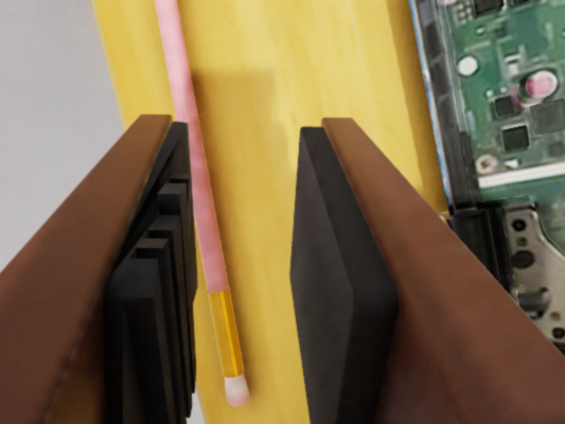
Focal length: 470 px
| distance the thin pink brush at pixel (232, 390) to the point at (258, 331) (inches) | 0.9 |
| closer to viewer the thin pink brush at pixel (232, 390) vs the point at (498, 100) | point at (498, 100) |
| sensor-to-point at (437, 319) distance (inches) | 1.1 |
